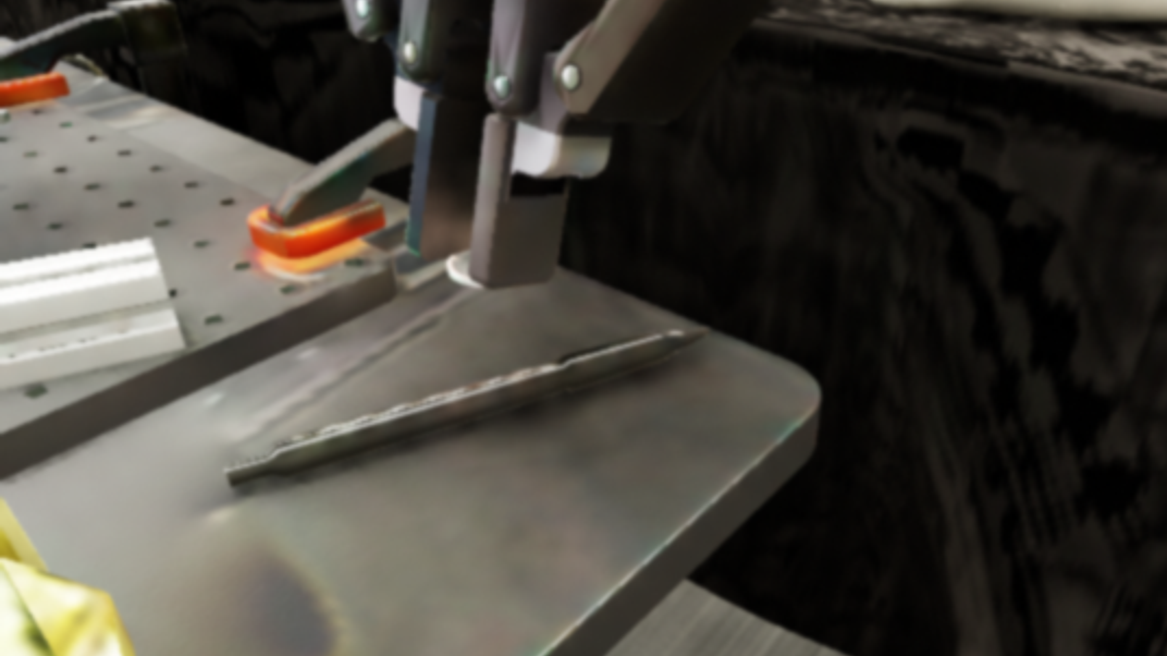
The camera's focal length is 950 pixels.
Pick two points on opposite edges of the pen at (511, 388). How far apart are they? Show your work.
Physical size ≈ 14.3 cm
Edge pixels: (226, 476), (708, 329)
Apparent size = √((708 - 226)² + (476 - 329)²) = 504 px
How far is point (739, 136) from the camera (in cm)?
38.0
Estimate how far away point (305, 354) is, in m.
0.30
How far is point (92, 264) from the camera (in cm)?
26.6
